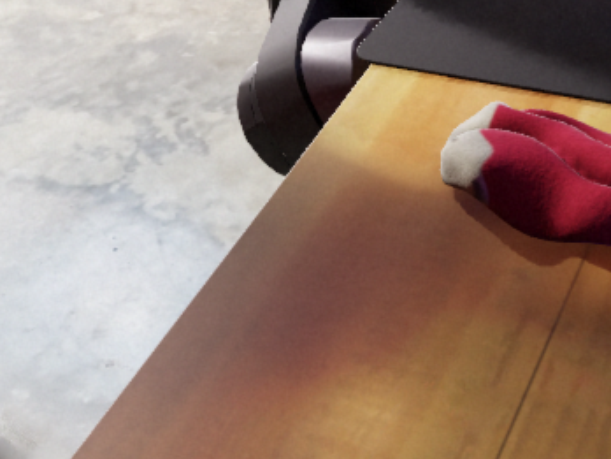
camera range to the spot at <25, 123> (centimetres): 202.4
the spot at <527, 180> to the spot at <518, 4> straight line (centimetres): 17.7
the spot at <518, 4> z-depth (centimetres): 58.8
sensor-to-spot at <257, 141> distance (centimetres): 73.7
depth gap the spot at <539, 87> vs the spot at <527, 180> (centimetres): 8.2
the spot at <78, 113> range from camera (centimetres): 202.3
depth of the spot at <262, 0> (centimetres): 226.2
